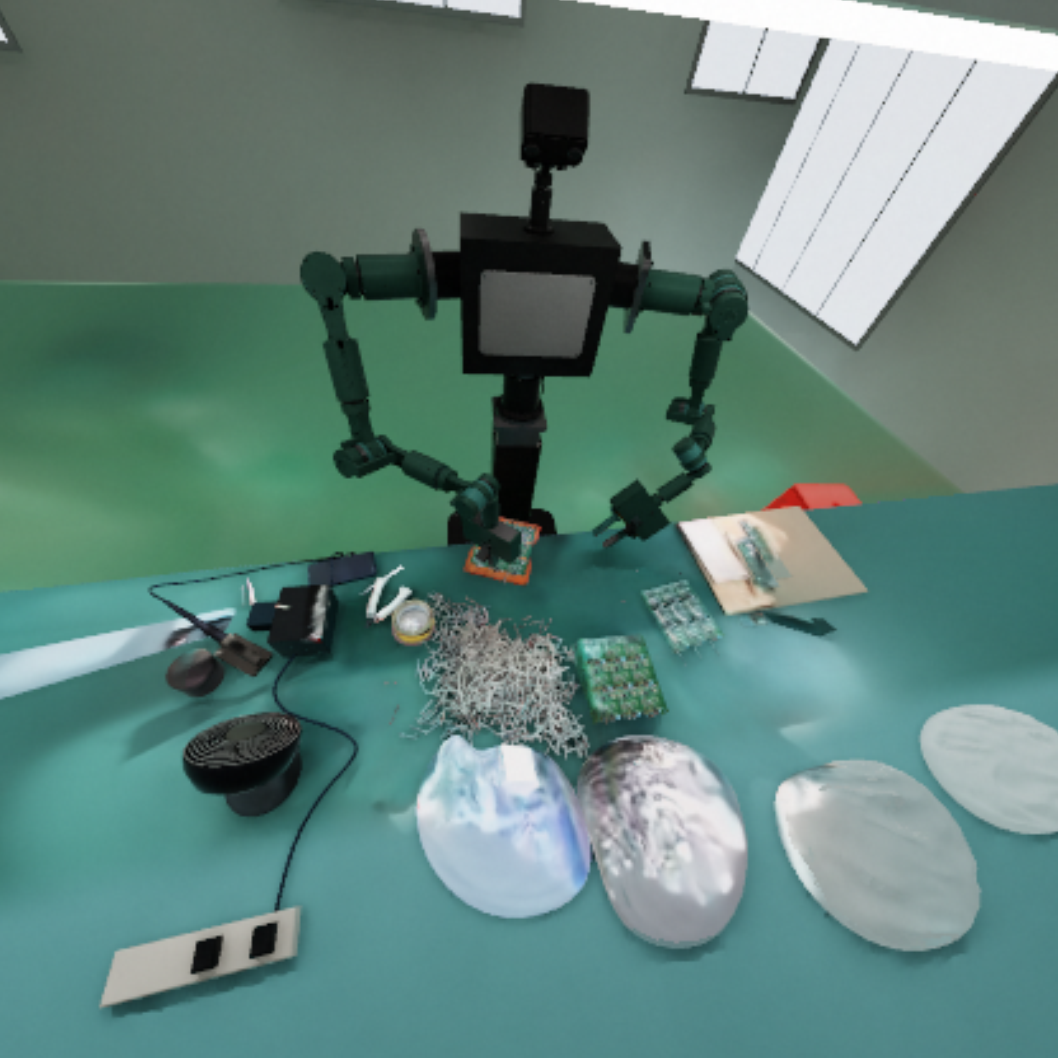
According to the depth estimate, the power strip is 63.3 cm from the camera.
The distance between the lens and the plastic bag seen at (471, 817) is 78.2 cm.
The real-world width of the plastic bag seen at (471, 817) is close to 32.2 cm.
